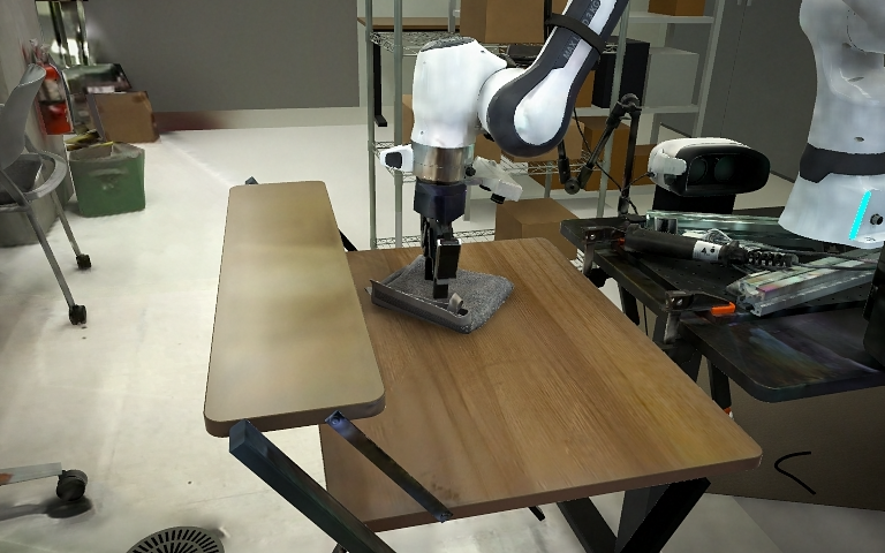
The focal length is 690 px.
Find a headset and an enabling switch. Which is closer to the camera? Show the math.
Headset: pixel (716, 166), depth ≈ 124.9 cm
Enabling switch: pixel (687, 249), depth ≈ 108.2 cm
Depths: 108.2 < 124.9
Answer: enabling switch
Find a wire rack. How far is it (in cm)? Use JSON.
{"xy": [492, 14], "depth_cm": 218.0}
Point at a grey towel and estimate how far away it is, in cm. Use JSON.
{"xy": [454, 311], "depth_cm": 92.6}
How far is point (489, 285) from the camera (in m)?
1.03
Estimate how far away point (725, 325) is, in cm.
96.1
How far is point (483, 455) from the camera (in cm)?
70.5
